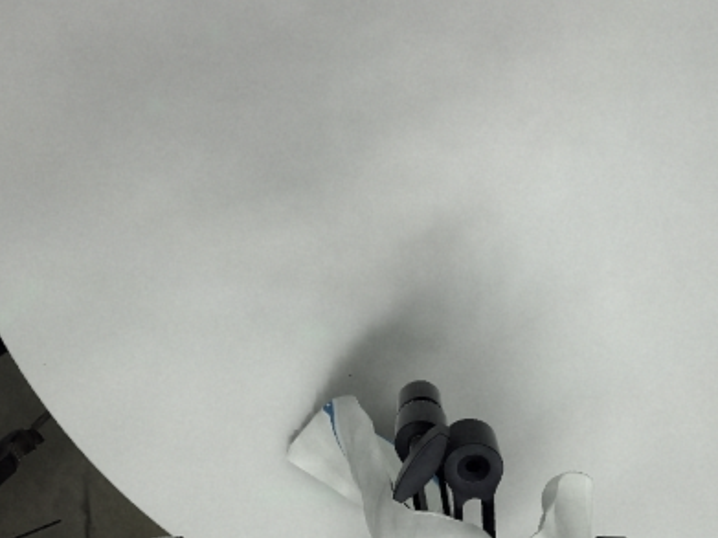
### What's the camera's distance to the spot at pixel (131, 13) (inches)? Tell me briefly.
The camera is separated from the spot at pixel (131, 13) by 21.2 inches.

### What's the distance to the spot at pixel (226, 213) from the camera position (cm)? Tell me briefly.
Measured from the camera, the spot at pixel (226, 213) is 56.7 centimetres away.

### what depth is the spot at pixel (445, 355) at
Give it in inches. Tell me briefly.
Relative to the camera, the spot at pixel (445, 355) sits at a depth of 22.8 inches.

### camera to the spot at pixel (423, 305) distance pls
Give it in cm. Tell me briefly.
The depth of the spot at pixel (423, 305) is 57.2 centimetres.

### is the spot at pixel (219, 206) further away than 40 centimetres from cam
yes

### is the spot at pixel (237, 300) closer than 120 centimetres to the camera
yes

